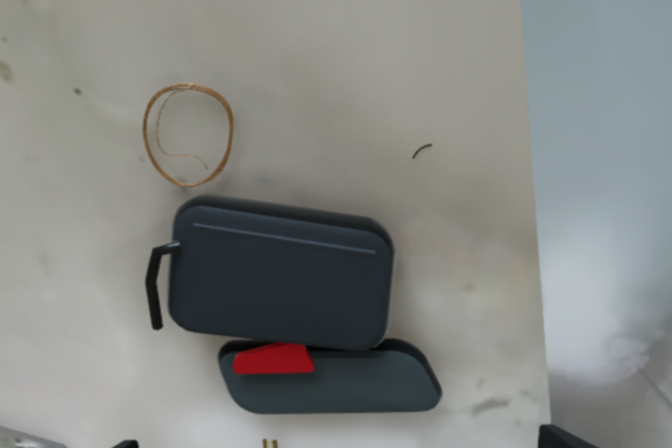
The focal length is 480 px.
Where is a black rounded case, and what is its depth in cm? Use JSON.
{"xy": [323, 265], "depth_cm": 13.4}
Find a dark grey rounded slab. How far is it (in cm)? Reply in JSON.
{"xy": [326, 379], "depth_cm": 14.9}
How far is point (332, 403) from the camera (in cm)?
15.2
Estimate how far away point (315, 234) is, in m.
0.131
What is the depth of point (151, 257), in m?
0.131
